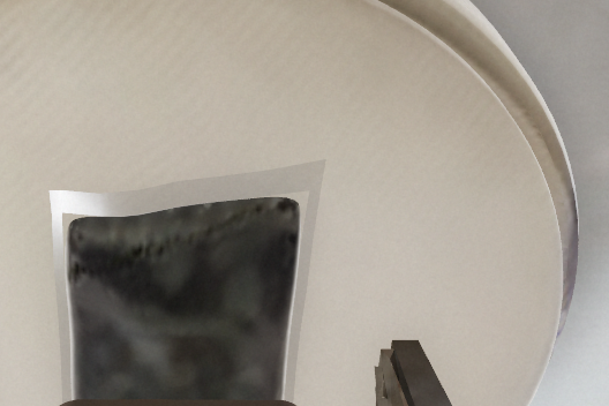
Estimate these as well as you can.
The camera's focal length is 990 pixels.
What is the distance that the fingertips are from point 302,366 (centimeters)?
approx. 3.2 centimeters
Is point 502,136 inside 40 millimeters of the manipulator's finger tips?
no
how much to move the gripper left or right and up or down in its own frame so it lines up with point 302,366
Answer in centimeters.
2.4 centimeters right / 1.0 centimeters down
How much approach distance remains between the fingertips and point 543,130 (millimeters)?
approx. 30 millimeters
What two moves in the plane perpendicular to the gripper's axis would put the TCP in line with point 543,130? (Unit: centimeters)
6.8 centimeters right / 3.3 centimeters up
